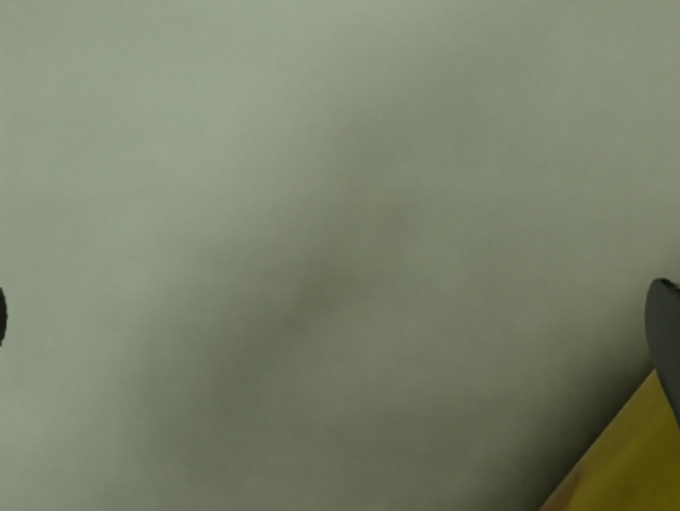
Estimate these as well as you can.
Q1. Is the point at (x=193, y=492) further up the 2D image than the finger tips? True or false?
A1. false

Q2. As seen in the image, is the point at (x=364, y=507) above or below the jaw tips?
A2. below

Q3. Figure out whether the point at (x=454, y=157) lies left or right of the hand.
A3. right

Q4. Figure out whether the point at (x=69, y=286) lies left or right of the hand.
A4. left

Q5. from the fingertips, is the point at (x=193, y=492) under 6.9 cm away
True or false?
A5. false

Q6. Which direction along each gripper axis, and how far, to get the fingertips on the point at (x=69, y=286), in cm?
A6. left 5.7 cm, down 2.7 cm, forward 6.4 cm

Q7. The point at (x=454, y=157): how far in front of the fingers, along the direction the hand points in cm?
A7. 7.2 cm

